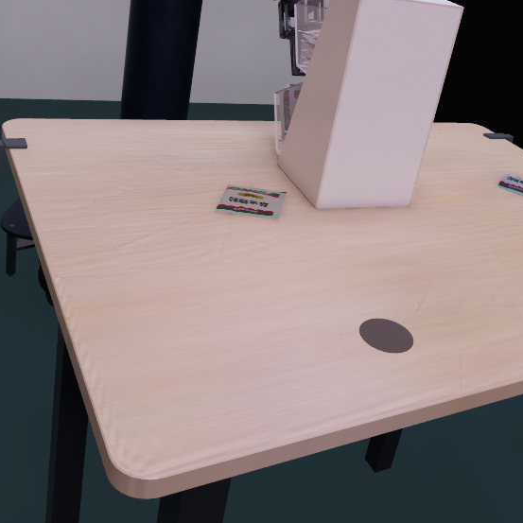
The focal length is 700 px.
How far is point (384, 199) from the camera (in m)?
0.857
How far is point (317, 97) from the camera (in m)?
0.811
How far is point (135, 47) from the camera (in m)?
1.529
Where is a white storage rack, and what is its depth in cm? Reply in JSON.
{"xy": [375, 31], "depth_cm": 75.0}
